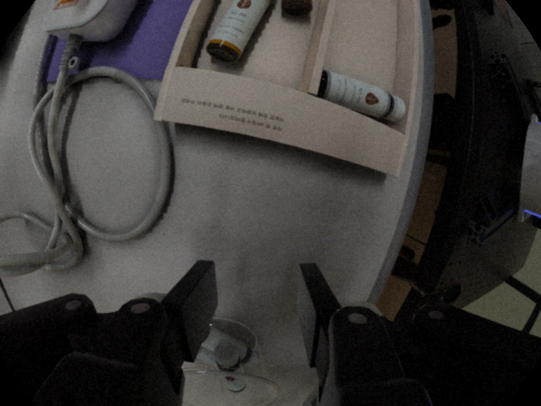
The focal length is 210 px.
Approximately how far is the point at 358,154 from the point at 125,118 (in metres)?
0.18

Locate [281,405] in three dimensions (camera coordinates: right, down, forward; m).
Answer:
(0.021, 0.399, 0.287)

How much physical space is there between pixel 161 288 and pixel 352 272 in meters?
0.19

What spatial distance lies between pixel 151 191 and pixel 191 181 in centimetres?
3.4

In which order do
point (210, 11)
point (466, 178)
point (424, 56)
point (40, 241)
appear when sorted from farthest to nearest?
point (466, 178), point (424, 56), point (40, 241), point (210, 11)

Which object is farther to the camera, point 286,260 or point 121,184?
point 286,260

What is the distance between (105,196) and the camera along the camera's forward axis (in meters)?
0.14

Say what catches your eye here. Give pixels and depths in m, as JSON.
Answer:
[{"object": "white bottle", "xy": [220, 43], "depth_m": 0.104}, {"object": "coiled white cable", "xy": [42, 172], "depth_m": 0.097}]

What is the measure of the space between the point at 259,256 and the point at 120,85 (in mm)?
185

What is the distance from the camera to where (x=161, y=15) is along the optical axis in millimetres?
108

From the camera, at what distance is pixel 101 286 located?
161mm

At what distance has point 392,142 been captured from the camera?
14.2 centimetres

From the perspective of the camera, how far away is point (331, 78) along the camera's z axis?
0.401 feet

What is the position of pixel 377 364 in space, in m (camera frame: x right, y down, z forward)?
(0.017, 0.025, 0.024)

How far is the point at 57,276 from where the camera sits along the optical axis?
0.481 ft

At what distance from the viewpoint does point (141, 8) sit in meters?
0.10

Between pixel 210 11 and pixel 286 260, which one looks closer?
pixel 210 11

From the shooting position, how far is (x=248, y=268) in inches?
7.18
